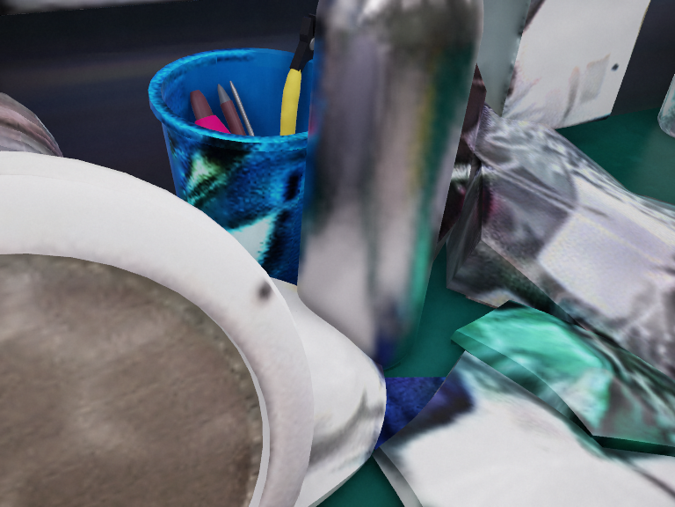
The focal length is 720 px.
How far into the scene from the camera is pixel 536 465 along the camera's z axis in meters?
0.326

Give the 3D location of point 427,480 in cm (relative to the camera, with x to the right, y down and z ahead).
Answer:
(4.1, 10.3, 32.4)

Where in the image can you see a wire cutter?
(308, 40)

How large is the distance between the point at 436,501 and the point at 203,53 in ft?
0.927

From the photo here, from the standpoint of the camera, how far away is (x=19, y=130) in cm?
36.6

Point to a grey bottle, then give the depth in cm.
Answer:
(355,185), 31.5 cm

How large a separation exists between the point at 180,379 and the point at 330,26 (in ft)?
0.506

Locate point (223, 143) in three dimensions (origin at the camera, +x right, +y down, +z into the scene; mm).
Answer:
(-56, -54, 351)

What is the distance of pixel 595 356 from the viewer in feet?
1.260

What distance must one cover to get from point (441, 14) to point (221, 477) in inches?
7.26

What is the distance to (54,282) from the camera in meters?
0.182

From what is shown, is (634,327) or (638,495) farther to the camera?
(634,327)

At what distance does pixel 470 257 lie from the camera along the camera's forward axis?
0.431 metres

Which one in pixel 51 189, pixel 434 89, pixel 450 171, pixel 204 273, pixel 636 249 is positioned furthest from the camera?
pixel 636 249

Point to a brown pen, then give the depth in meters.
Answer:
(231,112), 0.433 meters

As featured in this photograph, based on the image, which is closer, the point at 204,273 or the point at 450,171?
the point at 204,273

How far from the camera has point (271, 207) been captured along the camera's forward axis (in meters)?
0.385

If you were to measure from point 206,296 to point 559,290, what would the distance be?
0.283 m

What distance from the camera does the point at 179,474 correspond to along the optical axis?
0.222m

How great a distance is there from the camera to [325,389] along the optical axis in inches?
12.60
